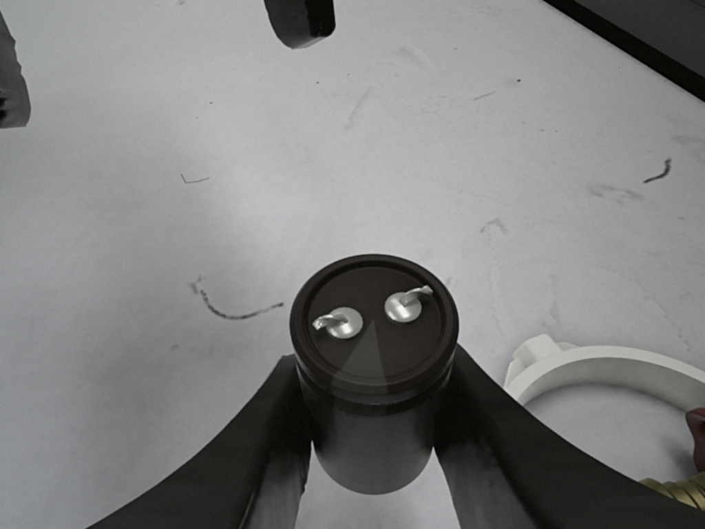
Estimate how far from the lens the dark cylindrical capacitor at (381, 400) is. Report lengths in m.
I'd say 0.081 metres.
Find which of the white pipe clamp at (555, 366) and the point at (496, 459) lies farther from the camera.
The white pipe clamp at (555, 366) sits farther back.
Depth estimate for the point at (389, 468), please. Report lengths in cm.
That's 10.4 centimetres.
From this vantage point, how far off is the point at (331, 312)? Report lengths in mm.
Depth: 89 millimetres.
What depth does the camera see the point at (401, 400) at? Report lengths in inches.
The depth is 3.2 inches.
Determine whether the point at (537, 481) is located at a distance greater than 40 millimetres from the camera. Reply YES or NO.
YES
